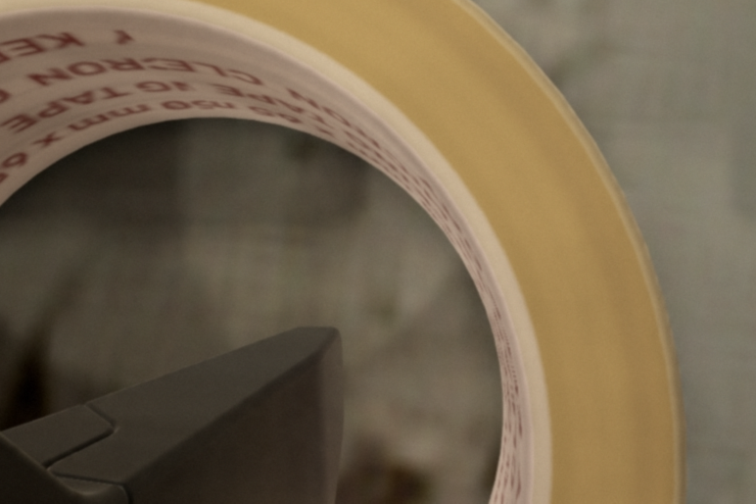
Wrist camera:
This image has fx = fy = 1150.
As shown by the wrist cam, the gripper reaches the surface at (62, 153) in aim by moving up.
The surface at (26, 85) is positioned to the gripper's left.
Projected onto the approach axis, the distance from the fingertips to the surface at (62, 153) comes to 0.037 metres.
